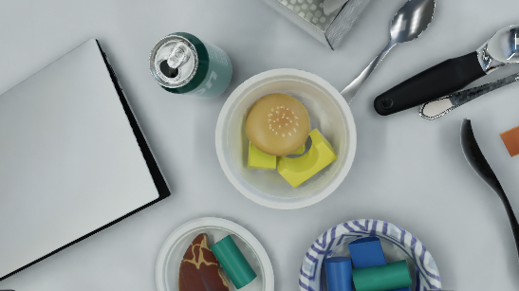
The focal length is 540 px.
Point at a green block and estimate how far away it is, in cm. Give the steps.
Location: (238, 271)
Edges: (219, 240), (247, 283)
Span in the image = √((247 − 219)² + (283 − 240)²) = 51 px
Actual span ≈ 6.0 cm
Distance = focal length × actual span ÷ span in the image = 540 × 6.0 ÷ 51 = 63.5 cm
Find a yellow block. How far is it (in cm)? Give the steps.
Location: (268, 160)
Edges: (248, 154), (275, 157)
Span in the image = √((275 − 248)² + (157 − 154)²) = 27 px
Actual span ≈ 3.1 cm
Distance = focal length × actual span ÷ span in the image = 540 × 3.1 ÷ 27 = 62.0 cm
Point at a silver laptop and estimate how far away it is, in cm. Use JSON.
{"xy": [53, 178], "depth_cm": 69.7}
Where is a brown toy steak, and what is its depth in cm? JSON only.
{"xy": [193, 268], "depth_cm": 67.4}
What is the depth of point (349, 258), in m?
0.618
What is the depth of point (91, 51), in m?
0.691
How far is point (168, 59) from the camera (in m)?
0.558
